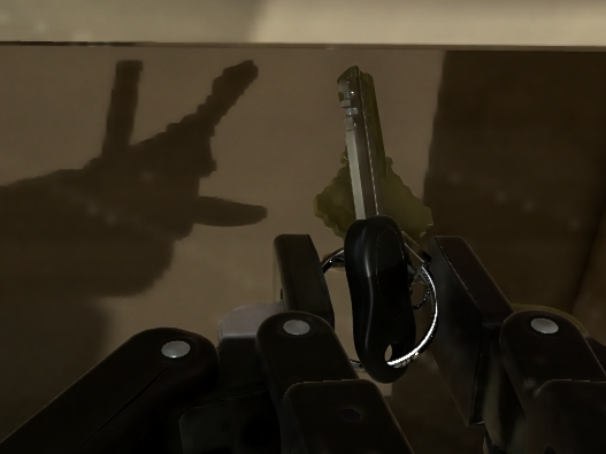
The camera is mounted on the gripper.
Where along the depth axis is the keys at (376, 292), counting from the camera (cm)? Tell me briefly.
It's 15.8 centimetres away.
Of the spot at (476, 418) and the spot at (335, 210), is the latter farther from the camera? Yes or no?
Yes
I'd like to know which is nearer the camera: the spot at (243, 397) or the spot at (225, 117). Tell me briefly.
The spot at (243, 397), I think.
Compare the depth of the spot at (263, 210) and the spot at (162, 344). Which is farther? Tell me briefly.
The spot at (263, 210) is more distant.
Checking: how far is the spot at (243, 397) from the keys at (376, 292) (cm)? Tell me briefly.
Just about 4.5 centimetres.
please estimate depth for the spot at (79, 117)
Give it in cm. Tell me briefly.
Somewhere near 23.8 centimetres.
